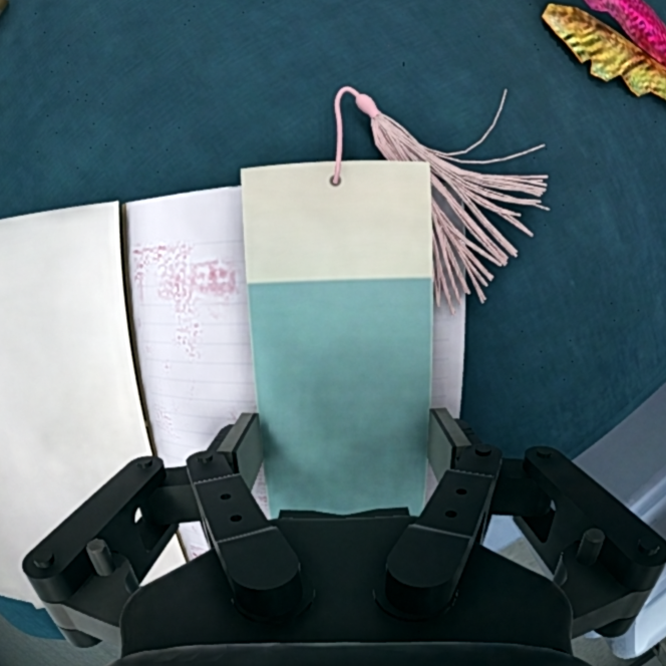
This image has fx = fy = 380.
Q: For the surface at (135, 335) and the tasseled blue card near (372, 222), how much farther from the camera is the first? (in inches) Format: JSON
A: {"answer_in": 1.0}
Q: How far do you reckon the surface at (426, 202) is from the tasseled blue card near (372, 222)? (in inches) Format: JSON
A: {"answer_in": 0.8}
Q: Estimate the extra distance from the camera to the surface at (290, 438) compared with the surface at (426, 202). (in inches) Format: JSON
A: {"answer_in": 0.8}
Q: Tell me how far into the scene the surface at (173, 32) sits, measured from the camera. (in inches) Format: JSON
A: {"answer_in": 5.1}
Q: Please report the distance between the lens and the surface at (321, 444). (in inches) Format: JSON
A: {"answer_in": 5.8}
